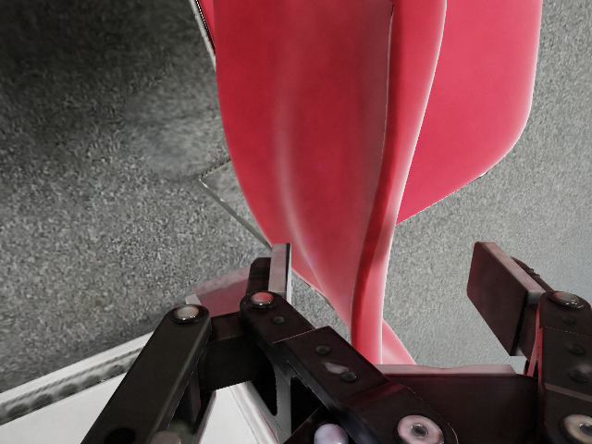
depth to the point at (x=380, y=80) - 18.0 centimetres.
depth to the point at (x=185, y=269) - 105.5 centimetres.
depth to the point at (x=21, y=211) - 81.8 centimetres.
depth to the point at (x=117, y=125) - 83.1 centimetres.
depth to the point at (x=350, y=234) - 24.1 centimetres.
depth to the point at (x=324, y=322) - 140.7 centimetres.
